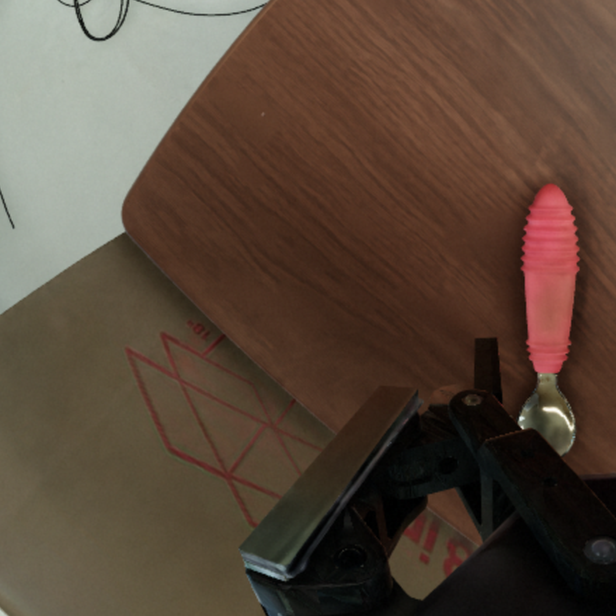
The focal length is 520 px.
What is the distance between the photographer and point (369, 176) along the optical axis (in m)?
0.214

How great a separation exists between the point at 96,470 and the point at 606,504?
196 mm

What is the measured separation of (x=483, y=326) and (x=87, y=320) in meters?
0.188

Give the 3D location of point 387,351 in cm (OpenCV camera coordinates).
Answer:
(3.7, 2.0, 23.9)

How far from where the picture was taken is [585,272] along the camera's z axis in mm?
197

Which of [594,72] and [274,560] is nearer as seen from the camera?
[274,560]

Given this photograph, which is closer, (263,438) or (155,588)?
(155,588)

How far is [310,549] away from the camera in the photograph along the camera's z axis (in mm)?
78

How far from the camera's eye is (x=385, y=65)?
196 millimetres

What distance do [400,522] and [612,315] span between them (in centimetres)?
15.0

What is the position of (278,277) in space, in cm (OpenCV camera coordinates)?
(-1.4, -1.4, 24.4)

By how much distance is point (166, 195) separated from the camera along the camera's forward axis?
0.249 metres

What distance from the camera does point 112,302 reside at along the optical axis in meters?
0.255

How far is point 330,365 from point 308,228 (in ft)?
0.221

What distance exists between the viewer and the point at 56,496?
18.8 centimetres

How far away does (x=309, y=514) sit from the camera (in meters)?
0.083

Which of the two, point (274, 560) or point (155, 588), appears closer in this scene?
point (274, 560)
